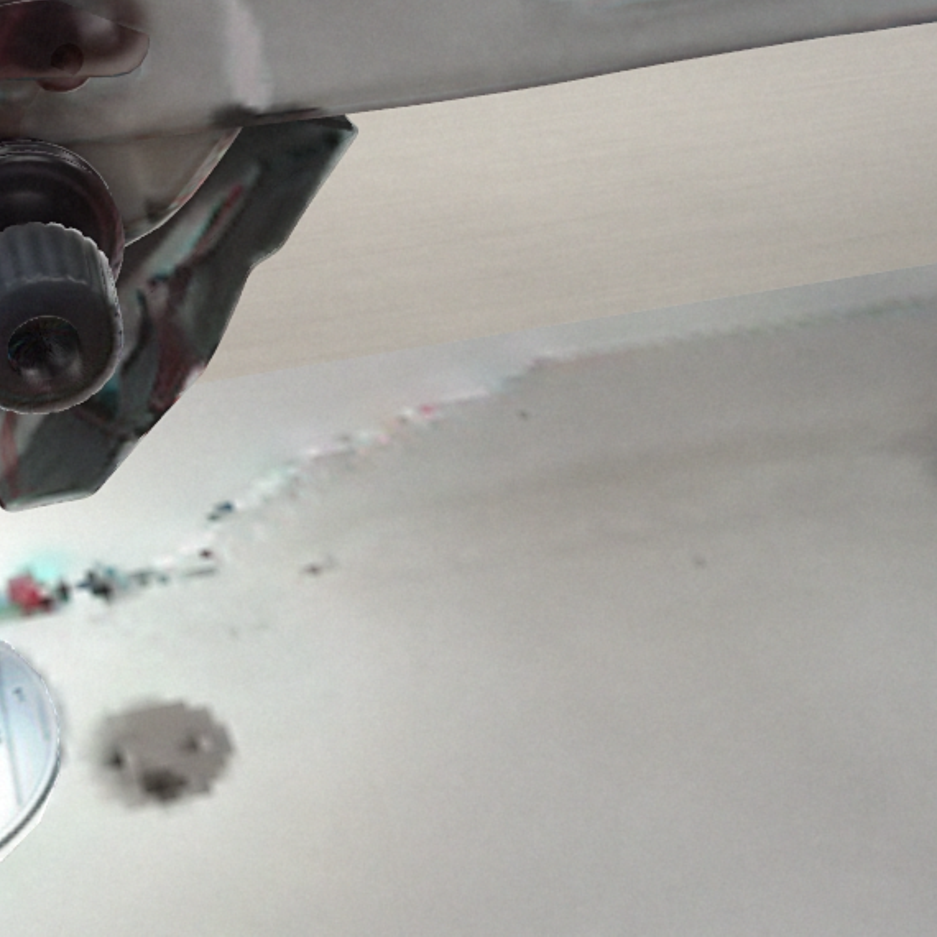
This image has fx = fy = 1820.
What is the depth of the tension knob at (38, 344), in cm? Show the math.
Real size ~ 2.0 cm
Opposite edges: (15, 225), (52, 410)
Size in pixels = sqrt((52 - 15)**2 + (410 - 225)**2) = 189 px
Distance from the camera = focal length * real size / size in pixels = 1820 * 2.0 / 189 = 19.3 cm
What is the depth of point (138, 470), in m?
0.37
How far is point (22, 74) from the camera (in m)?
0.20
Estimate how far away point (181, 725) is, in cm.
31.4
